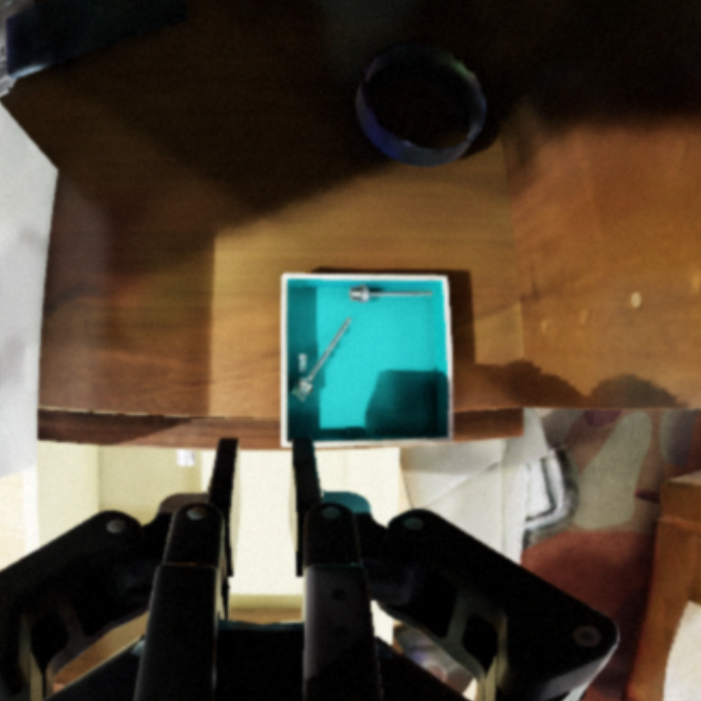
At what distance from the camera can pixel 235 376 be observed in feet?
0.726

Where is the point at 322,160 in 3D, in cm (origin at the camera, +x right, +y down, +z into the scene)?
(-1.2, -9.0, 23.4)

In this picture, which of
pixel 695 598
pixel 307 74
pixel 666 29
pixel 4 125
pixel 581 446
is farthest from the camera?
pixel 581 446

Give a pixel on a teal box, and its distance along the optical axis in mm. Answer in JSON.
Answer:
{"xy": [388, 361], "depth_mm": 231}

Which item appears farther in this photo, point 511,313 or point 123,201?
point 511,313

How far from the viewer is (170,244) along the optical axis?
0.220 metres

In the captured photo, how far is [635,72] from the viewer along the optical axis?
5.57 inches

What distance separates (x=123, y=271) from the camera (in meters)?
0.215

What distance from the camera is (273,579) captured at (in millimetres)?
541

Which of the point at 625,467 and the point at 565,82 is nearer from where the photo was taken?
the point at 565,82

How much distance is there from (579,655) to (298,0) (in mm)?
304

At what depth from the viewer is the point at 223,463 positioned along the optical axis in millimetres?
140

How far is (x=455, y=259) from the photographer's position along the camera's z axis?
242 millimetres

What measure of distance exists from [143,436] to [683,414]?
5.907 feet

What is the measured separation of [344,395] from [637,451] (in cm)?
158.9

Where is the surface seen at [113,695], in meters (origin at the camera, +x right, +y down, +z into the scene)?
(-0.035, 0.058, 0.066)

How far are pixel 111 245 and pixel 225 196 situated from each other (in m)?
0.058

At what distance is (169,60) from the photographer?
0.225m
